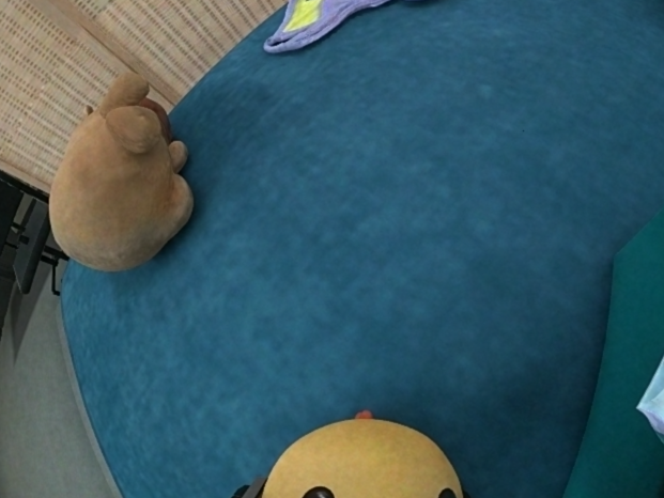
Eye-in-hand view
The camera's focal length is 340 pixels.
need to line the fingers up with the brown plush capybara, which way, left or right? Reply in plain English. Aligning the TCP with the brown plush capybara requires a shift to the left.
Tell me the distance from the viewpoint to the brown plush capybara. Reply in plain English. The distance from the camera to the brown plush capybara is 7.8 inches.
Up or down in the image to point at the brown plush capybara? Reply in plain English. In the gripper's camera frame, the direction toward the brown plush capybara is up.
